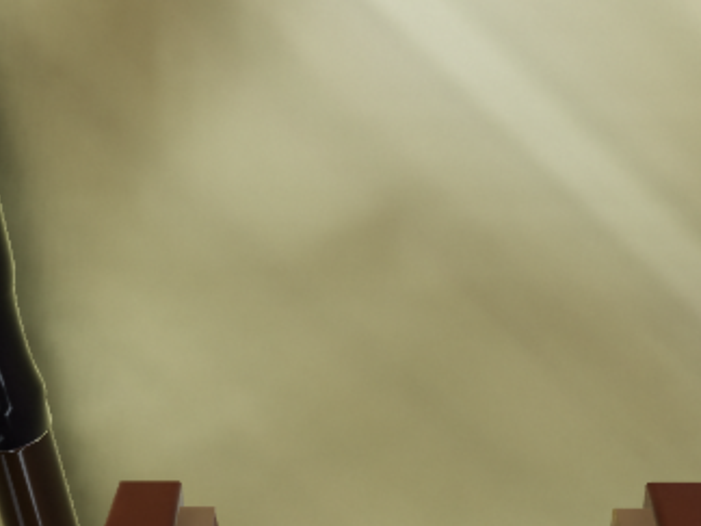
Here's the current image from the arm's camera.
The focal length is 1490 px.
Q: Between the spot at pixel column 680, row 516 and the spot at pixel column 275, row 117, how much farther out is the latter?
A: ~6.2 cm.
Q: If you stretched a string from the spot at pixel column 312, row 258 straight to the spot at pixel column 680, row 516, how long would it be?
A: ~7.3 cm.
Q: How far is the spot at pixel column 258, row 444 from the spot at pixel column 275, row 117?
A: ~3.6 cm.
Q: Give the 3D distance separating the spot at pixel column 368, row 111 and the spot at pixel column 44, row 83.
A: ~3.1 cm.
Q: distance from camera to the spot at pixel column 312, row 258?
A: ~14.8 cm.
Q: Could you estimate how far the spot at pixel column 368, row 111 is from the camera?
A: ~14.2 cm.
